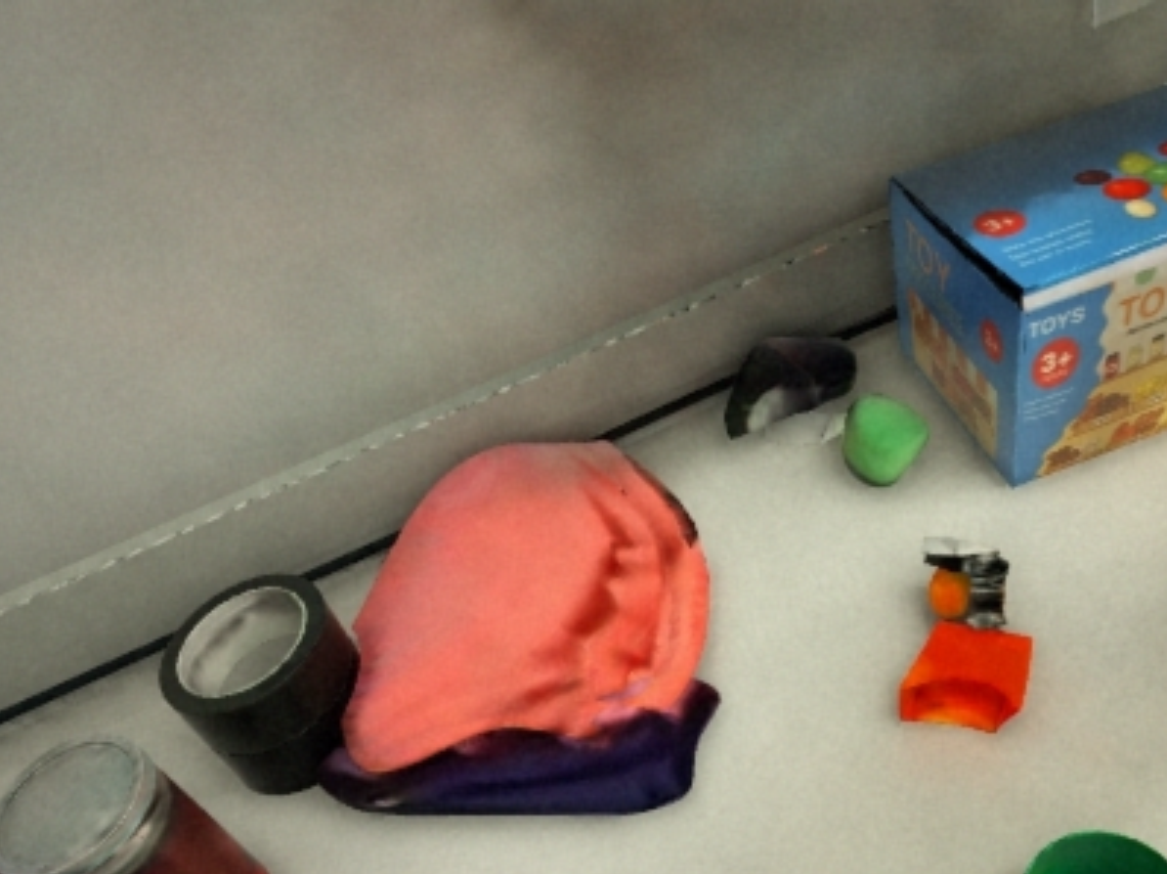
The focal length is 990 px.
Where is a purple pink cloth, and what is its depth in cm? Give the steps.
Pixel: (587, 766)
Opposite edges: (346, 805), (697, 740)
Span in pixels = √((697 - 346)² + (805 - 740)²) = 357 px
Real span ≈ 23.5 cm
Depth = focal length · real span / span in pixels = 990 · 23.5 / 357 = 65.2 cm
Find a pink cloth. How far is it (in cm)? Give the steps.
Pixel: (526, 620)
Opposite edges: (352, 625), (706, 562)
Span in pixels = √((706 - 352)² + (625 - 562)²) = 360 px
Real span ≈ 26.2 cm
Depth = focal length · real span / span in pixels = 990 · 26.2 / 360 = 72.0 cm
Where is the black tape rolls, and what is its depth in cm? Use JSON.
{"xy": [262, 772], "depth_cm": 66.5}
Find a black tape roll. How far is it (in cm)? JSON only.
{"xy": [215, 720], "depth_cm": 62.2}
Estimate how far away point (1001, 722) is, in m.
0.603
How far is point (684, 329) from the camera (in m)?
0.818
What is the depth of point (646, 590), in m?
0.717
